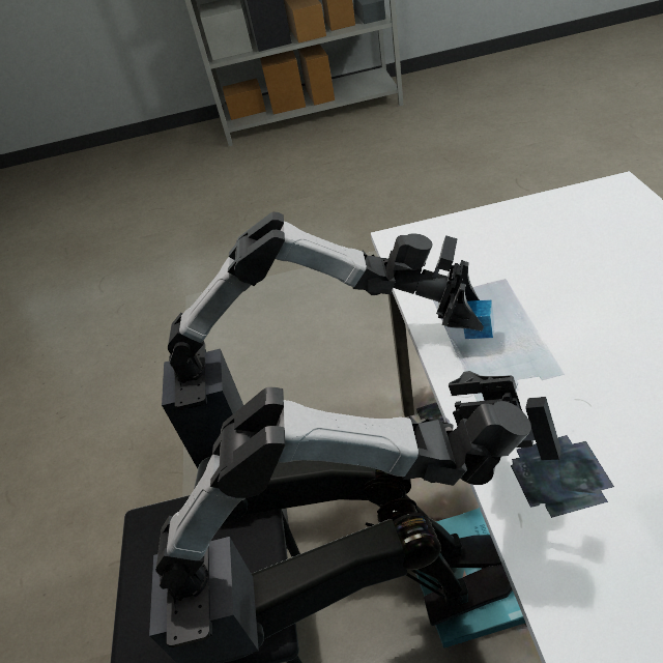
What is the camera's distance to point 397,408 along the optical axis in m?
2.167

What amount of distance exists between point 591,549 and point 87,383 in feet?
7.109

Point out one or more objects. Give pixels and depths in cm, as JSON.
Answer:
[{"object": "blue cube", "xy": [483, 306], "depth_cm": 123.8}]

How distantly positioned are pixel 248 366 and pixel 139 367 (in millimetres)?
497

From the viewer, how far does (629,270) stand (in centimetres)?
139.1

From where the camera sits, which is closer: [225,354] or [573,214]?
[573,214]

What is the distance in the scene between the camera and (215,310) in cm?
122.1

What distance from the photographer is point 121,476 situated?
7.052 ft

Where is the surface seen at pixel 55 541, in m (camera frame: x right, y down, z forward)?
(-0.933, 0.709, 1.996)

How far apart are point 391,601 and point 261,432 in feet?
3.884

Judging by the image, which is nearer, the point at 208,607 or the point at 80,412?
the point at 208,607

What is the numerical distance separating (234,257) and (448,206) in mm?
2102

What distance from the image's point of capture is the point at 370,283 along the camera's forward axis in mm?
1193

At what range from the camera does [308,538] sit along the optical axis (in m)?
1.855

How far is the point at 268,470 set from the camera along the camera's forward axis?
732 millimetres

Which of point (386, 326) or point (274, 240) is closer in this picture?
point (274, 240)

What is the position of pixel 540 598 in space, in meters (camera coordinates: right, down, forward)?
(0.319, 0.407, 0.901)

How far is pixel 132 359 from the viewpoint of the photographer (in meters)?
2.601
